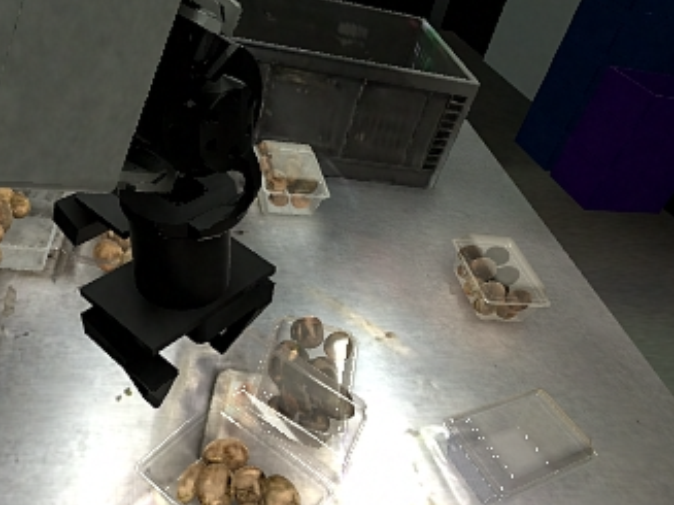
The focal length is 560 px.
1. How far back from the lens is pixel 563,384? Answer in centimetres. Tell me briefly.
Maybe 80.9 cm.
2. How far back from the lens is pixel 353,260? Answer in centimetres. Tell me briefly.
Maybe 93.8 cm.
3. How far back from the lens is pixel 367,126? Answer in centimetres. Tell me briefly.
Maybe 111.5 cm.
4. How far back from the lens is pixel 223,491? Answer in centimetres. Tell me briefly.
Maybe 50.8 cm.
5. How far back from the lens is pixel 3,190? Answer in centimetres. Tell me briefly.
Maybe 79.7 cm.
